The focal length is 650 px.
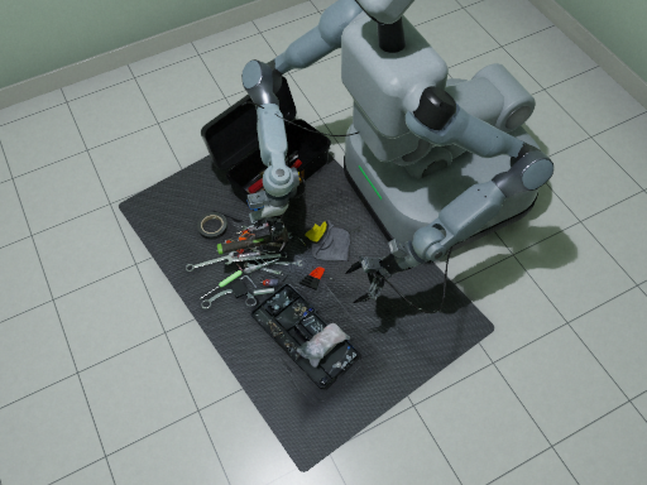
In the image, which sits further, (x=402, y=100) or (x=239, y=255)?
(x=239, y=255)

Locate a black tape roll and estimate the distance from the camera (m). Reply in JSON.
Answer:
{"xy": [204, 220], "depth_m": 2.386}

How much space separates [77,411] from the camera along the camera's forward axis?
203.5 centimetres

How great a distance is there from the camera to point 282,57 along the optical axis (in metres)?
2.011

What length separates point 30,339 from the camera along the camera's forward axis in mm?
2169

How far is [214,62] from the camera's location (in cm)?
285.8

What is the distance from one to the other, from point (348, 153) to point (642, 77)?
1284 millimetres

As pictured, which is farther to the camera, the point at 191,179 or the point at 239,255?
the point at 191,179

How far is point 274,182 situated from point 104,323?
805 mm

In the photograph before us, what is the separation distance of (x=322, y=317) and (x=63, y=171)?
1.203m

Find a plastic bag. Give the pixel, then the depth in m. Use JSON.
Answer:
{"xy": [327, 337], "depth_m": 2.089}

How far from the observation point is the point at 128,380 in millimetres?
2085

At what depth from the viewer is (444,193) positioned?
213.6 centimetres

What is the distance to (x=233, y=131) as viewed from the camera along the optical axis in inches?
93.46

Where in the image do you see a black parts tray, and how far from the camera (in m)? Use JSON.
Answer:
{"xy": [293, 310], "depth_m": 2.200}

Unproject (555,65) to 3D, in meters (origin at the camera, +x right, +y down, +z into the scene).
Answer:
(1.002, -0.767, 2.809)

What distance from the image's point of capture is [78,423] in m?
2.014

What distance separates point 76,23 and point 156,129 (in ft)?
1.705

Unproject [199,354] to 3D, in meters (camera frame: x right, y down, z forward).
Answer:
(-0.408, 0.366, 2.129)
